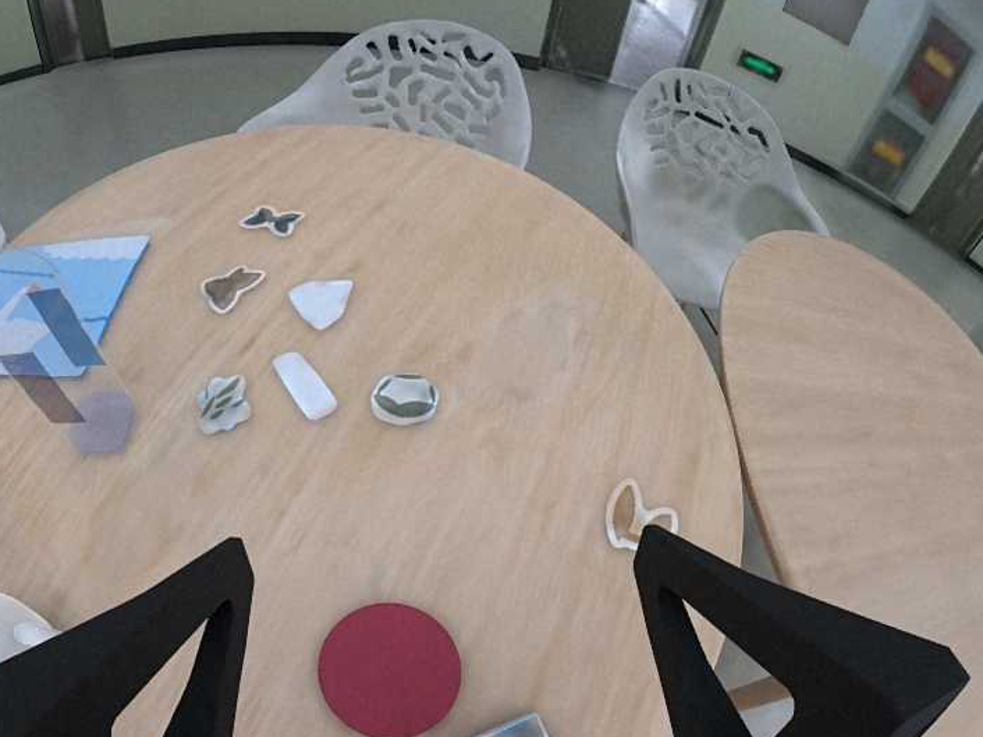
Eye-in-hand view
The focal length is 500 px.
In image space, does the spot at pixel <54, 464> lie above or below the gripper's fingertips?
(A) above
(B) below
A

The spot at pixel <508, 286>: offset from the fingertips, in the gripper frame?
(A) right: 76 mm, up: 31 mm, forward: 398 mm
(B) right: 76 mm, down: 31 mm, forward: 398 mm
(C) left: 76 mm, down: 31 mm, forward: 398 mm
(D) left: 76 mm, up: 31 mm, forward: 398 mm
B

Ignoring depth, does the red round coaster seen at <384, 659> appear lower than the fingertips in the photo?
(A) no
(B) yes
B

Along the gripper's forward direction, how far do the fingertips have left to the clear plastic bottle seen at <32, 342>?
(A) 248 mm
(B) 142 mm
B

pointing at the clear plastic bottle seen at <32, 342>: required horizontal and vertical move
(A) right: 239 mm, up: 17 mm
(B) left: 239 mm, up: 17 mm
B

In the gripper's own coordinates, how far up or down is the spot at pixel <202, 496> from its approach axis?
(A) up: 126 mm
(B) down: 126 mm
B

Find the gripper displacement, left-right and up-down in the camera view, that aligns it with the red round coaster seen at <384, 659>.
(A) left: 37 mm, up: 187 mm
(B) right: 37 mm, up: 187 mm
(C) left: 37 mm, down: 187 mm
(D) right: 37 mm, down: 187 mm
C

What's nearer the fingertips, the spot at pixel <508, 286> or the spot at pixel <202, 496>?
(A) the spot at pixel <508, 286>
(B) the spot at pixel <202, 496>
B

